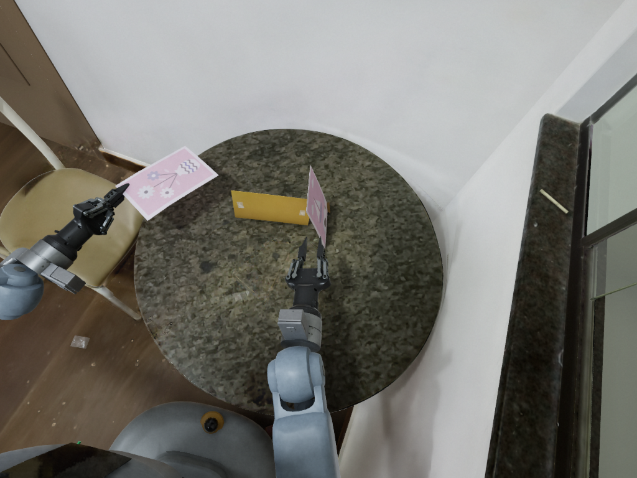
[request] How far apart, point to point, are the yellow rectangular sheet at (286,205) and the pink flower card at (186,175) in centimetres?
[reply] 23.9 cm
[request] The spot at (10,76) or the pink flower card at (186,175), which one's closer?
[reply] The pink flower card at (186,175)
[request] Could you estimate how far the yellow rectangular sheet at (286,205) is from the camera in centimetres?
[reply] 89.6 cm
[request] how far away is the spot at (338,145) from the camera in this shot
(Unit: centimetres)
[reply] 110.8 cm
